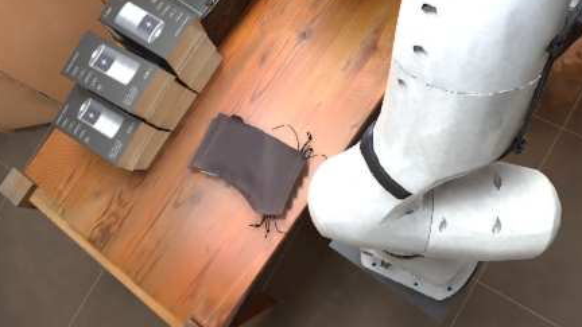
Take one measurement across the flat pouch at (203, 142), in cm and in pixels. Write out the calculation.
True span: about 12.0 cm
Opposite edges: (190, 168), (217, 118)
Span in the image = sqrt((217 - 190)^2 + (168 - 118)^2) = 57 px
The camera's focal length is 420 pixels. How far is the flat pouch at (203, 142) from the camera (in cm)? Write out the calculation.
Depth = focal length * true span / span in the image = 420 * 12.0 / 57 = 88.4 cm
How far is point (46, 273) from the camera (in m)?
1.75
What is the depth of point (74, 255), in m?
1.73
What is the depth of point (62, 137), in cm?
99.6
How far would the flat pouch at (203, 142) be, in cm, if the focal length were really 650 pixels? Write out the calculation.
Depth = focal length * true span / span in the image = 650 * 12.0 / 57 = 136.8 cm
